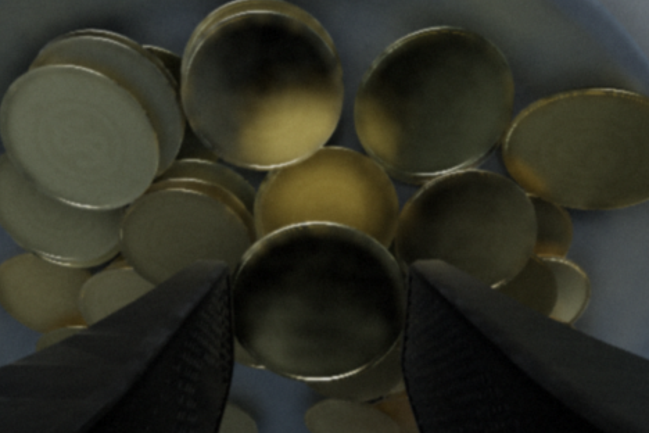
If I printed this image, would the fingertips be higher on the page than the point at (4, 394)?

Yes.

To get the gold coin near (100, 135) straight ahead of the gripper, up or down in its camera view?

Up, as the camera sees it.

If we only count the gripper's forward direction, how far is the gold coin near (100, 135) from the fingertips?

0.023 meters ahead.

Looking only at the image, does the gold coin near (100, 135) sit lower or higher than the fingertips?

The gold coin near (100, 135) is higher in the image.

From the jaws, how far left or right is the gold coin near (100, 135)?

Just about 0.047 meters left.

